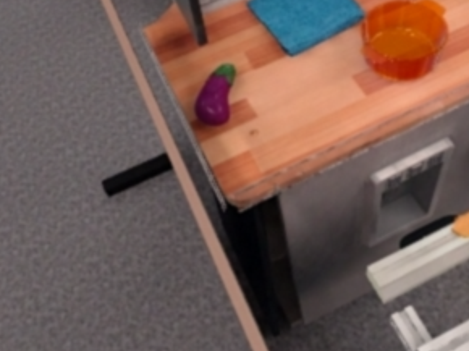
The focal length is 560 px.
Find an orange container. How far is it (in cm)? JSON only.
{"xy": [401, 33], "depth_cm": 61.8}
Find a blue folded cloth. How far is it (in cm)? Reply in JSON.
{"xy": [322, 2], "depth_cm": 64.9}
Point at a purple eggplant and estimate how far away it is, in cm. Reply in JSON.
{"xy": [217, 107], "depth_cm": 56.0}
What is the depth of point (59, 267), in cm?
115.8
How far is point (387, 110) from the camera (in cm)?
56.4
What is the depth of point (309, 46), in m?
0.620
